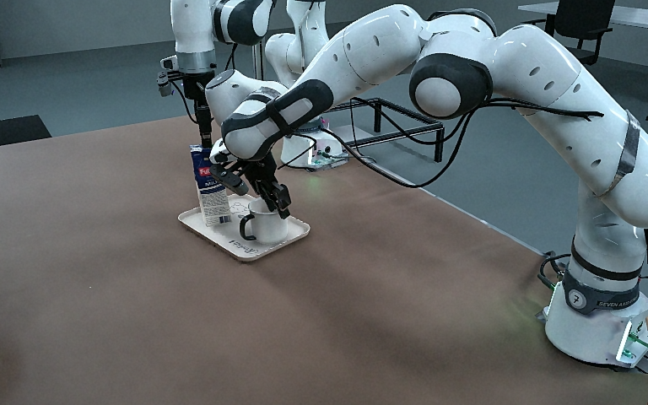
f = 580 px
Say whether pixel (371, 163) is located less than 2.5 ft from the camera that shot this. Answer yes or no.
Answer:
no
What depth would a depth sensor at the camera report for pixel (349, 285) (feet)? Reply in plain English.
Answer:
4.1 ft from the camera.
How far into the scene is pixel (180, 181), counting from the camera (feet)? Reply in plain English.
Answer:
5.7 ft.
